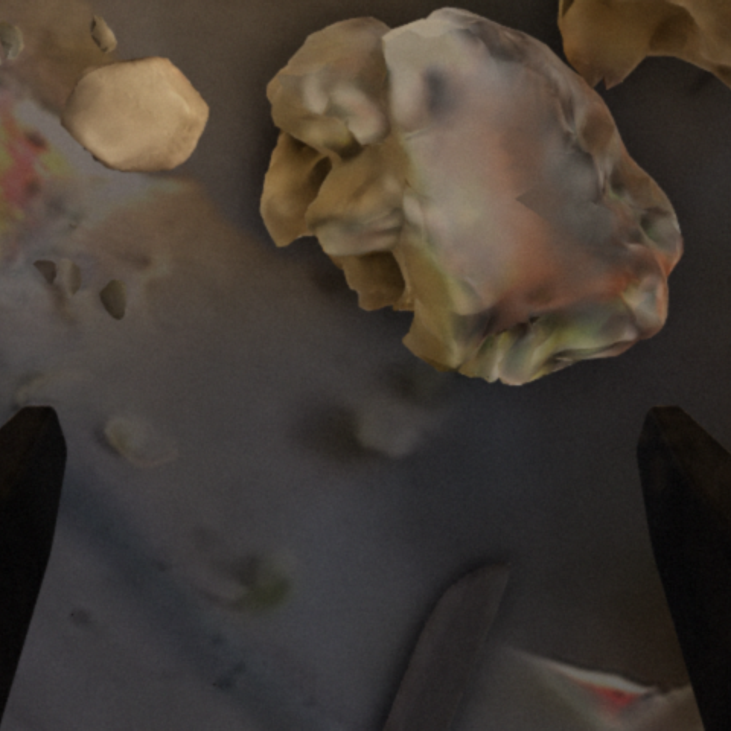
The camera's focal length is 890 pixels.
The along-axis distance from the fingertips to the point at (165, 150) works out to 0.07 meters.
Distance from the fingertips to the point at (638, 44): 0.09 meters.
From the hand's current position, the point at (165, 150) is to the left.
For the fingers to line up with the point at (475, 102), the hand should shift 0.02 meters right.
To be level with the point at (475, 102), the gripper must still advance 0.05 meters.
